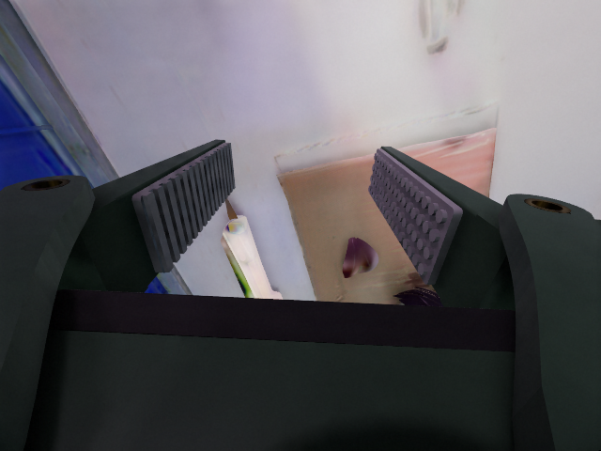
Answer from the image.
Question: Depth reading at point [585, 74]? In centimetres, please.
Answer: 17.6

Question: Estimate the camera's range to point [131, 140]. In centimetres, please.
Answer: 20.7

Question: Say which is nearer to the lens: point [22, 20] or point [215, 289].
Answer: point [22, 20]

